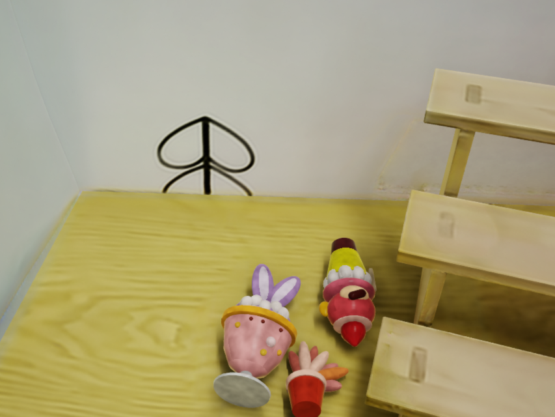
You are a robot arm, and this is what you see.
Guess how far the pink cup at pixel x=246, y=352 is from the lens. Somewhere near 36.9 cm.
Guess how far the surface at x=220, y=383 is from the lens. Somewhere near 36.0 cm.
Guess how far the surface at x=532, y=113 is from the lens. Somewhere near 34.4 cm.
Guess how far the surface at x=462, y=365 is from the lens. Somewhere near 34.4 cm.
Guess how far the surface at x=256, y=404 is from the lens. Somewhere near 37.0 cm.
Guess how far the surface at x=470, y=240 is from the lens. Somewhere near 34.3 cm.
